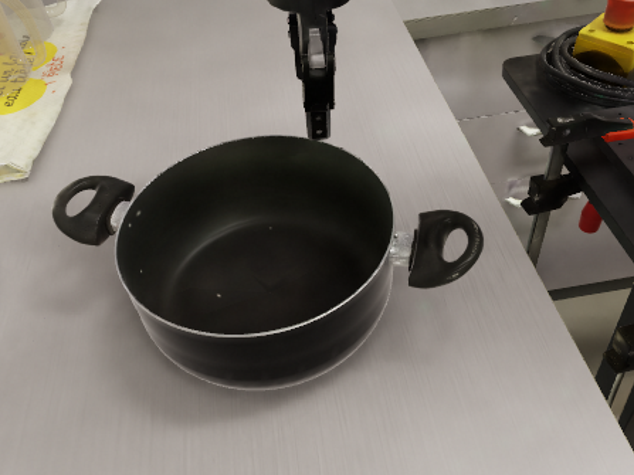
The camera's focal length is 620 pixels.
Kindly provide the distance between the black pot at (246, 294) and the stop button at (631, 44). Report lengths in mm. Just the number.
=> 515
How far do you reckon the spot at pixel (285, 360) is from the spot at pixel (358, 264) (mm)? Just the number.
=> 170
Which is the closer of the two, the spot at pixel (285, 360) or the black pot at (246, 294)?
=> spot at pixel (285, 360)
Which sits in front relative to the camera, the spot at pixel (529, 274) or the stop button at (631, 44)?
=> spot at pixel (529, 274)
